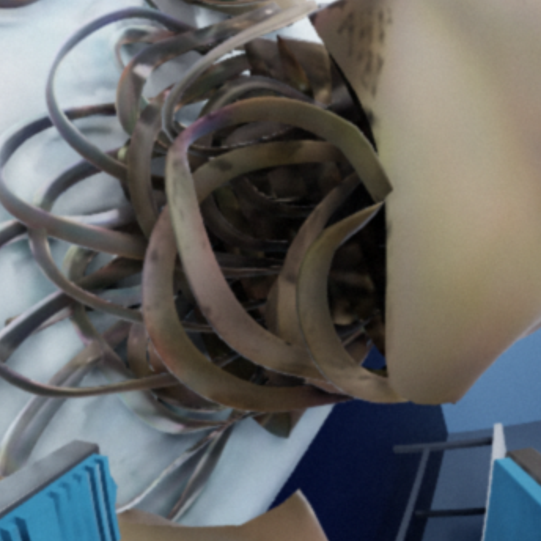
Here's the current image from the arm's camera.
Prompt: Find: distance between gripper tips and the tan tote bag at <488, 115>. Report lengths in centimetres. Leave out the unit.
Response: 23.9

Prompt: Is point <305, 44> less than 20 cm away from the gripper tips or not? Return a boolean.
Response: False

